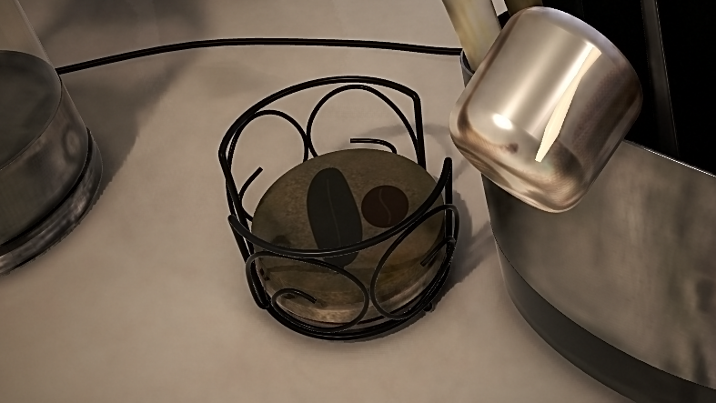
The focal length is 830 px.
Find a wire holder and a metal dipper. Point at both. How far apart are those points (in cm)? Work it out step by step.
Wire holder: pixel (252, 275), depth ≈ 41.2 cm
Metal dipper: pixel (543, 134), depth ≈ 22.4 cm
Offset in the image plane ≈ 13.3 cm
Depth offset = 41.2 − 22.4 = 18.8 cm
Total distance = √(offset in the image plane² + depth offset²) = √(13.3² + 18.8²) = 23.0 cm
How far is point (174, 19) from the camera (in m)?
0.664
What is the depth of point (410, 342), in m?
0.412
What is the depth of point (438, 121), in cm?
53.6
